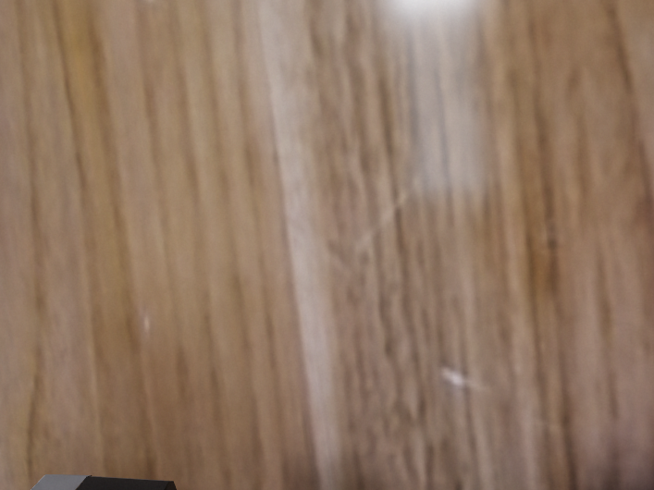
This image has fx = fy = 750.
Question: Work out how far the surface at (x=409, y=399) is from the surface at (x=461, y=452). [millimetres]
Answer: 13 mm

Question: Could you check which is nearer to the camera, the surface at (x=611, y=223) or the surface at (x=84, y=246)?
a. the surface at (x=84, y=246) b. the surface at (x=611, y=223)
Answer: b

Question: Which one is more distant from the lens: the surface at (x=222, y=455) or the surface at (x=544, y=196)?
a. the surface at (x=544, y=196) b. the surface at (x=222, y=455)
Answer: b

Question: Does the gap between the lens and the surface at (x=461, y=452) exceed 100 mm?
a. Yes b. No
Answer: a

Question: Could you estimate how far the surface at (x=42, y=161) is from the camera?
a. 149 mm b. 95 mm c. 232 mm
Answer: a

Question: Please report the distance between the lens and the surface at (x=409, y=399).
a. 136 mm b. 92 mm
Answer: a

